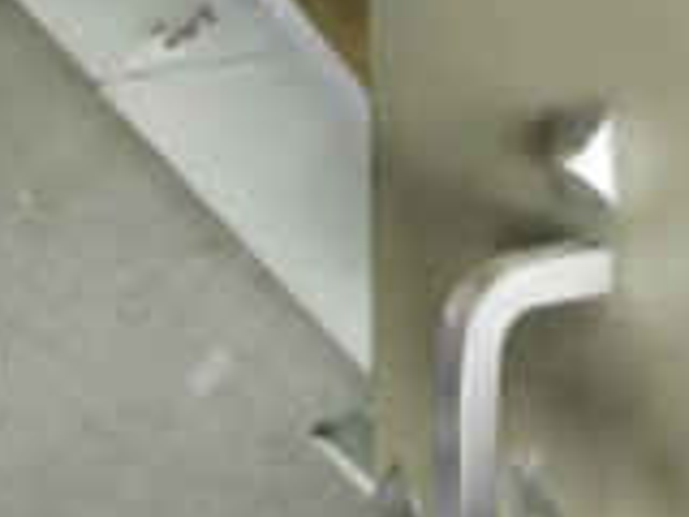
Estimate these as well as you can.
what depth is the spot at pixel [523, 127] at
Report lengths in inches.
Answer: That's 6.7 in.
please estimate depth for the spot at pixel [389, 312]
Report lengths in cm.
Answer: That's 23.3 cm.
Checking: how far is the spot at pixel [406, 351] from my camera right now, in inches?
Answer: The spot at pixel [406, 351] sits about 8.9 in away.
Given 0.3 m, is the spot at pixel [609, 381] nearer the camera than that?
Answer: yes
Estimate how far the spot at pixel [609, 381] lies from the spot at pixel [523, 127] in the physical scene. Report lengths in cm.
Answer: My estimate is 5.2 cm.
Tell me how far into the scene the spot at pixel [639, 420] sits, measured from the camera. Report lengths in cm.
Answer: 15.0 cm.
